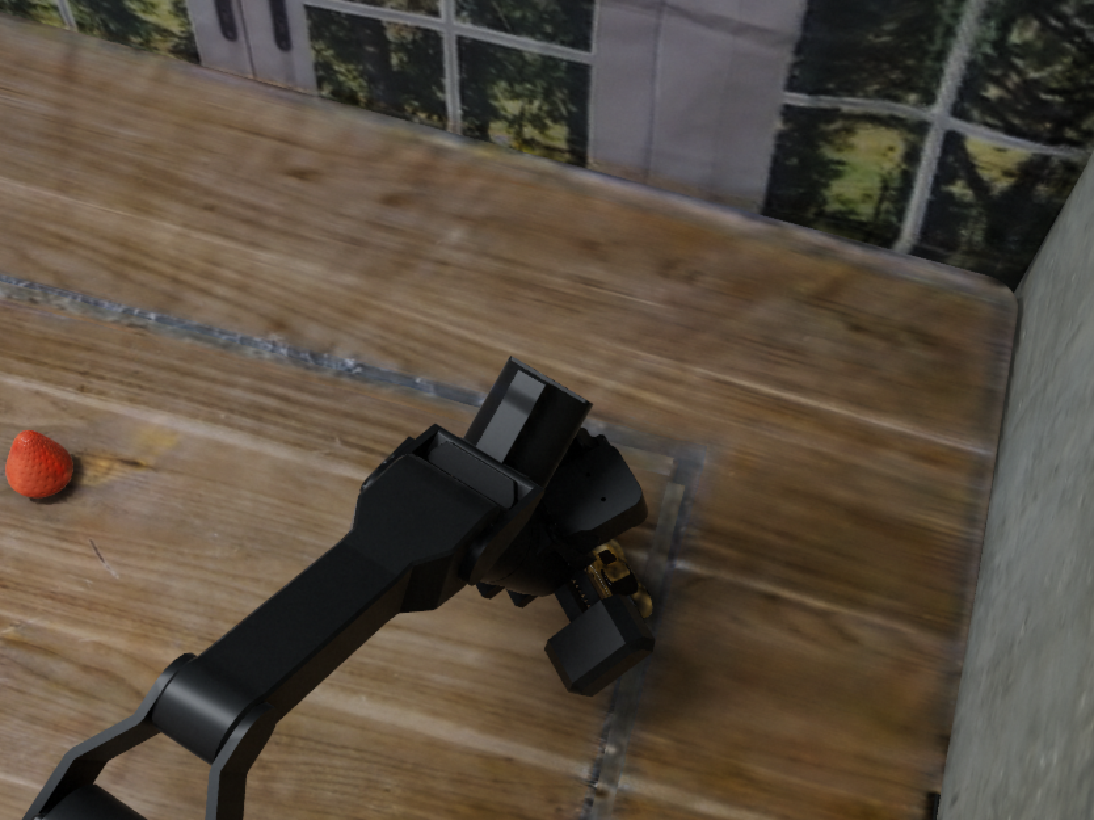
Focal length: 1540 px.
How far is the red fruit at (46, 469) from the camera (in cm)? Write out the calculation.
Real size ≈ 4.4 cm
Opposite edges: (9, 455), (70, 479)
Size in the image = √((70 - 9)² + (479 - 455)²) = 66 px
Distance = focal length · real size / size in the image = 1540 · 4.4 / 66 = 102.7 cm
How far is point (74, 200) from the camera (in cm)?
122.2
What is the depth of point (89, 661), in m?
1.034
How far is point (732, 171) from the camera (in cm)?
128.4
